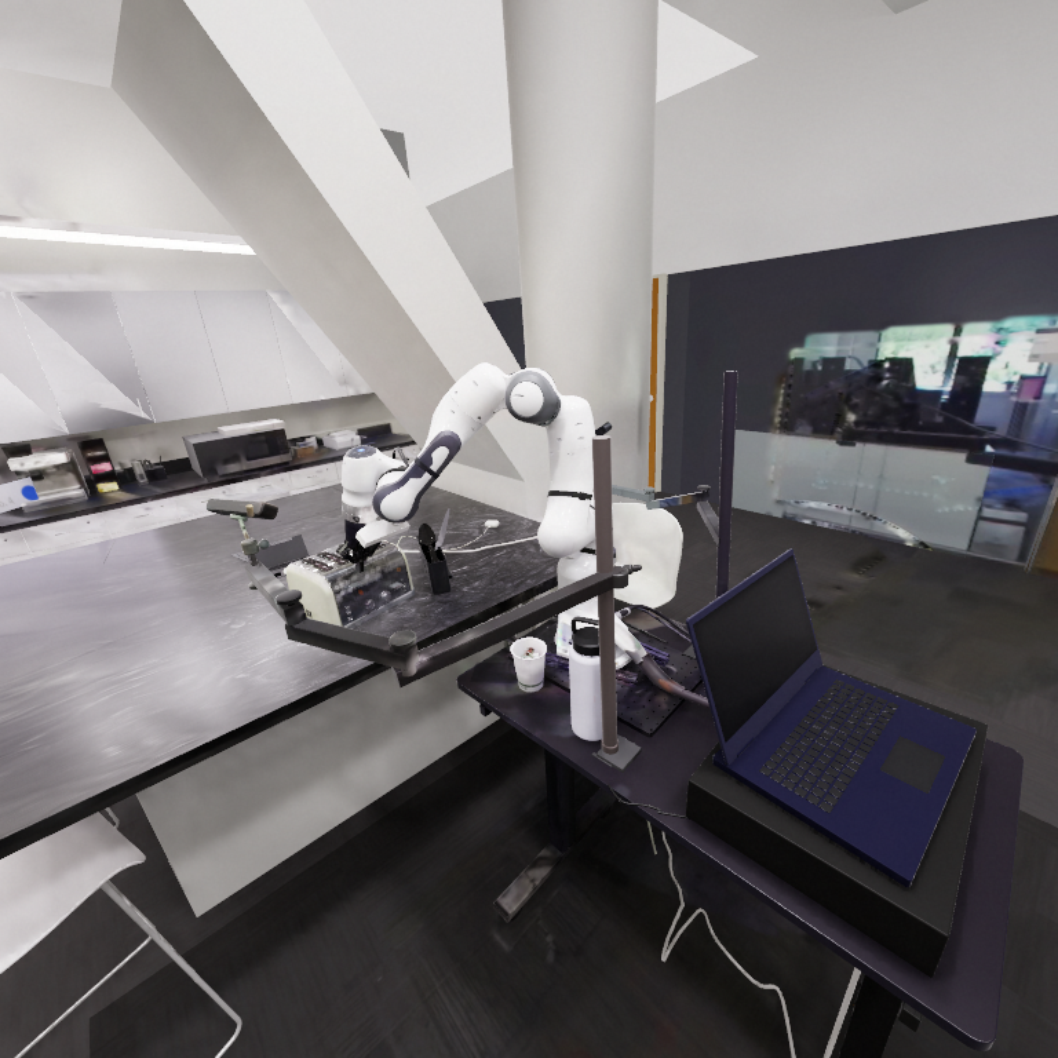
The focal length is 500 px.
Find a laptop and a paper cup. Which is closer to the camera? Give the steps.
Laptop: at (847, 768), depth ≈ 83.9 cm
Paper cup: at (535, 675), depth ≈ 120.6 cm
Depths: 83.9 < 120.6
Closer: laptop
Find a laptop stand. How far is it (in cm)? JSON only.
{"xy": [773, 843], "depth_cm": 77.0}
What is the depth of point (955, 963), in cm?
67.2
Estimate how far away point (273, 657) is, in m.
1.292
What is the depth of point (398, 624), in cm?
140.1
